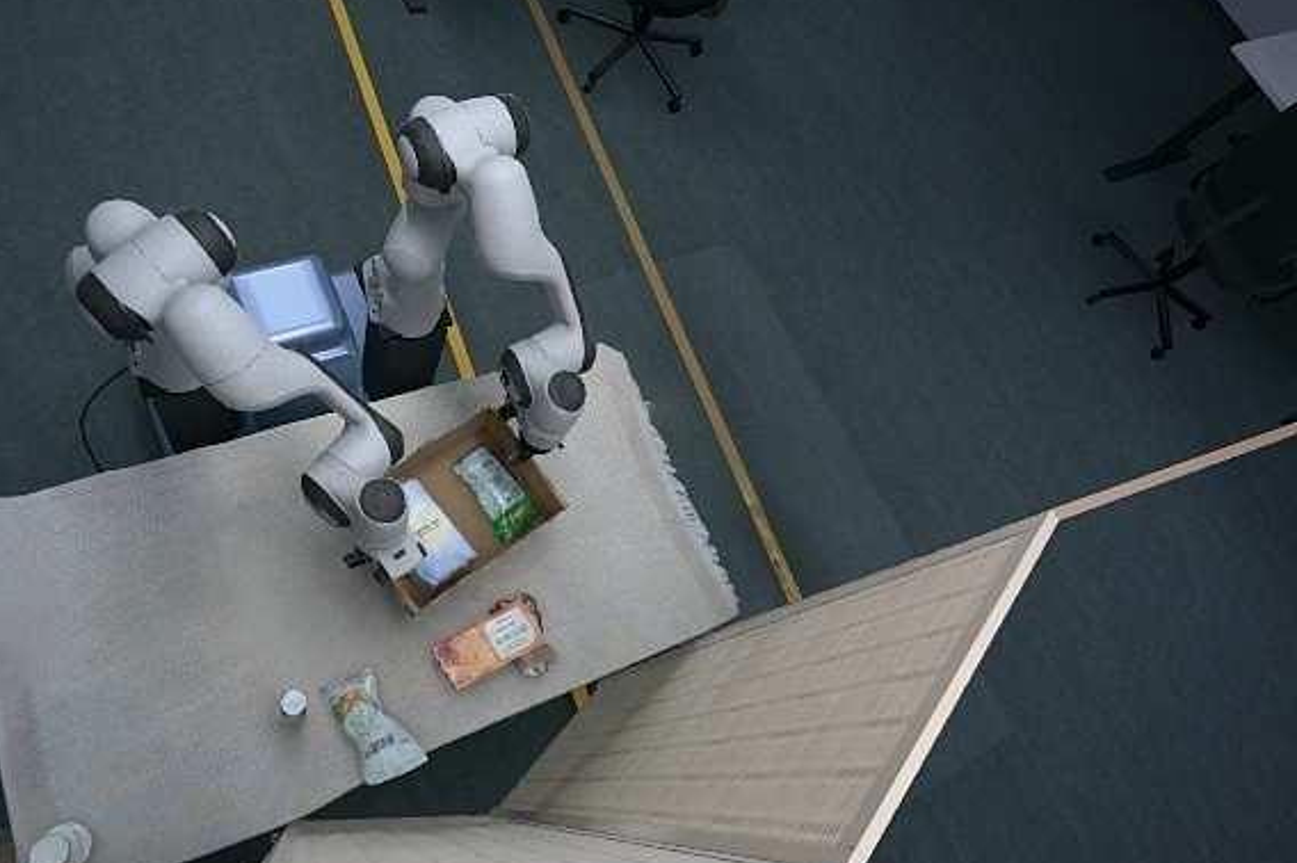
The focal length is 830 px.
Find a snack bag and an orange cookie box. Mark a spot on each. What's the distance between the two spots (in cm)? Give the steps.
Snack bag: at (492, 487), depth ~ 170.6 cm
Orange cookie box: at (514, 635), depth ~ 165.1 cm
Difference in the image plane ~ 29.6 cm
Depth difference = 170.6 - 165.1 = 5.5 cm
Straight-line distance = sqrt(difference in the image plane**2 + depth difference**2) = sqrt(29.6**2 + 5.5**2) = 30.1 cm
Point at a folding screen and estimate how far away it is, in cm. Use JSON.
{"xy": [777, 779], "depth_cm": 99.9}
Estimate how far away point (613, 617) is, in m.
1.781
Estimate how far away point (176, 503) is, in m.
1.627
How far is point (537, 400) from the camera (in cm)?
141.3
